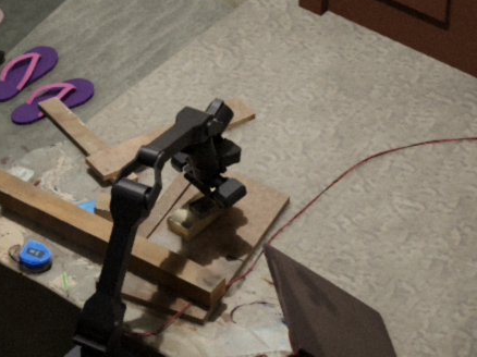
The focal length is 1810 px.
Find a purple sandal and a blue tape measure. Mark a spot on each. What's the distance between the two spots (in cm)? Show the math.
Purple sandal: pixel (5, 86), depth ≈ 453.3 cm
Blue tape measure: pixel (28, 256), depth ≈ 381.1 cm
Difference in the image plane ≈ 40.3 cm
Depth difference = 453.3 - 381.1 = 72.2 cm
Total distance = √(difference in the image plane² + depth difference²) = √(40.3² + 72.2²) = 82.7 cm
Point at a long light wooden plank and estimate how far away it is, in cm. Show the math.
Pixel: (92, 235)
Edge pixels: (25, 215), (38, 187)
Apparent size = √((38 - 25)² + (215 - 187)²) = 31 px
Actual size ≈ 6.8 cm
Depth = focal length × actual size / apparent size = 1810 × 6.8 / 31 = 397.0 cm
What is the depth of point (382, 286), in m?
3.783
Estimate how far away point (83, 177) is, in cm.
405.1
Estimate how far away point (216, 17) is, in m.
4.741
